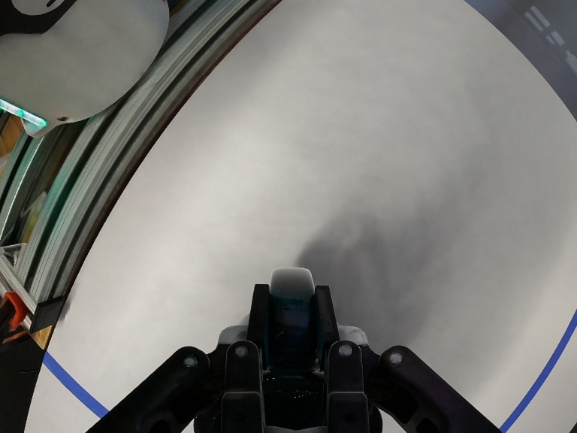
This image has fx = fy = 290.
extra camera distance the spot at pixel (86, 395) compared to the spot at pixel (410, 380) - 13.4 cm
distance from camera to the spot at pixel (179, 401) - 9.3 cm
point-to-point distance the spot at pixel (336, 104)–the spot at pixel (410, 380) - 20.5 cm
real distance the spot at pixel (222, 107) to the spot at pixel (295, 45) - 8.6 cm
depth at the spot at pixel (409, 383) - 8.1 cm
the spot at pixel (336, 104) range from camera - 22.3 cm
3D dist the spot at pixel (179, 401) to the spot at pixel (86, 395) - 24.4 cm
